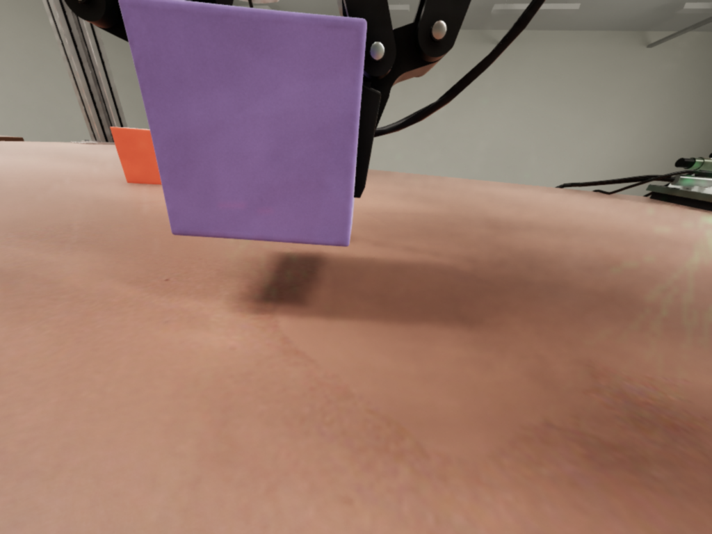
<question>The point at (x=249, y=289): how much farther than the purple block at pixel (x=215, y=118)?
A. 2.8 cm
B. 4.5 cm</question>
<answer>B</answer>
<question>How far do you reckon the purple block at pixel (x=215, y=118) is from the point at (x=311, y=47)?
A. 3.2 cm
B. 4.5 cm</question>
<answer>A</answer>
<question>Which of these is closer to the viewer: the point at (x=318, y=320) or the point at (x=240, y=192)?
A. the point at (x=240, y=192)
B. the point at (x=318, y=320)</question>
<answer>A</answer>
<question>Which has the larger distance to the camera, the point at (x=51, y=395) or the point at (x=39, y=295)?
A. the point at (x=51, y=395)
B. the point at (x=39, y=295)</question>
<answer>B</answer>
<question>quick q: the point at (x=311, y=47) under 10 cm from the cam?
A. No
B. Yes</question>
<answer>B</answer>
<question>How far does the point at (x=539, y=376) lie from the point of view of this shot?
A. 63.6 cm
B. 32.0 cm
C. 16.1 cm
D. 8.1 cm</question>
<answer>D</answer>
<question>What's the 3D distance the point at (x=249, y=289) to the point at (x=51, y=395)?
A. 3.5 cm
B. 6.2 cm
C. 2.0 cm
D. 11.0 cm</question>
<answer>B</answer>
